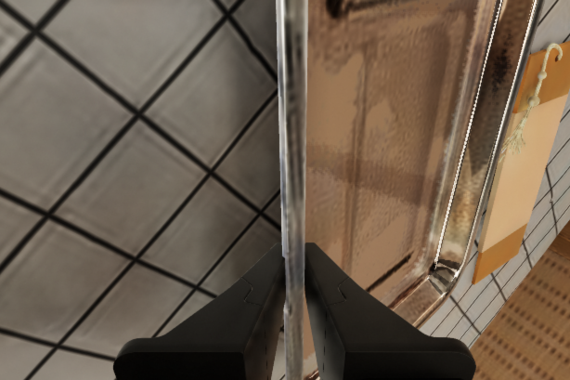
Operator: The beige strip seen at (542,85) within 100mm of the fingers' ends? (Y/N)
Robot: N
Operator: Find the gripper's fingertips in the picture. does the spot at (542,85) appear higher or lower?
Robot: higher
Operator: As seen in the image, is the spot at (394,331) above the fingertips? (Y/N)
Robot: N
